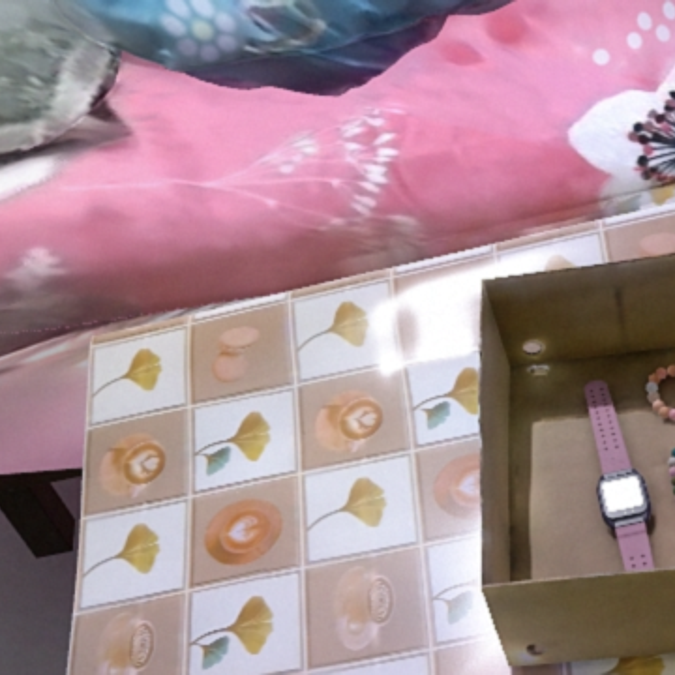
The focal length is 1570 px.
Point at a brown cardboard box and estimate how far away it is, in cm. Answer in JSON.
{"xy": [574, 599], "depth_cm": 114.4}
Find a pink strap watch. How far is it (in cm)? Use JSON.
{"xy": [625, 482], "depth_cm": 129.3}
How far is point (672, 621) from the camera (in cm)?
116.5
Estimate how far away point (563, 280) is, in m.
1.329
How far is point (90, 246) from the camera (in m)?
1.597
